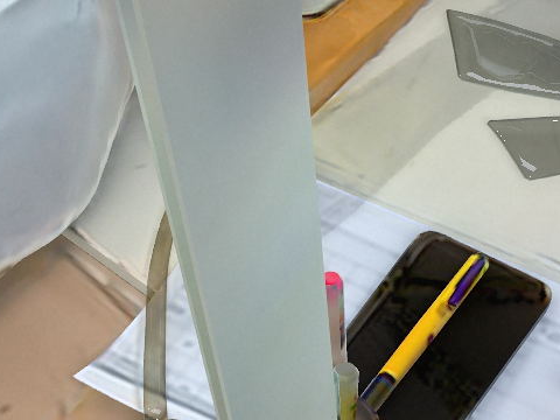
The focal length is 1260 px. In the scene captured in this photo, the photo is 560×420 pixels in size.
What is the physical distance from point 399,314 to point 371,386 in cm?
5.1

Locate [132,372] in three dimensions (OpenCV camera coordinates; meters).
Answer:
(-0.075, 0.083, 0.644)

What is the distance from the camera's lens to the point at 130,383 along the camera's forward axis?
637 mm

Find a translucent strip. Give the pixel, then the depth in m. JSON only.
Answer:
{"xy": [151, 382], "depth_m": 0.628}

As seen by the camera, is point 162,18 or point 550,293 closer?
point 162,18

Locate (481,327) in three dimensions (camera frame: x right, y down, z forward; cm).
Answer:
(10.2, 6.0, 64.0)

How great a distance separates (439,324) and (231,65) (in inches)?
16.42

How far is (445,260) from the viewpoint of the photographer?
0.67 m

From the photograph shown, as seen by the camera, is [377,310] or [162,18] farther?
[377,310]

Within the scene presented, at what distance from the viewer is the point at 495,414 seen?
24.38 inches

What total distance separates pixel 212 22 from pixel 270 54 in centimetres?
2.3

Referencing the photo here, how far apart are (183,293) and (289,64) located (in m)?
0.44

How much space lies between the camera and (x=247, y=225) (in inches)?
10.72

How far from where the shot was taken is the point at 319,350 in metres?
0.34

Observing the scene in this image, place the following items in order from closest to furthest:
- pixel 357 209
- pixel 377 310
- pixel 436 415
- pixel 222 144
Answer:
pixel 222 144, pixel 436 415, pixel 377 310, pixel 357 209

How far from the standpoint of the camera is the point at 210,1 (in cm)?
21.9

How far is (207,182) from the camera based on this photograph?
249 mm

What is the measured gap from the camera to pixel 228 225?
0.870 ft

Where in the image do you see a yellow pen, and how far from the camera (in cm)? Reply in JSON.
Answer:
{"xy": [478, 266], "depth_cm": 64.8}
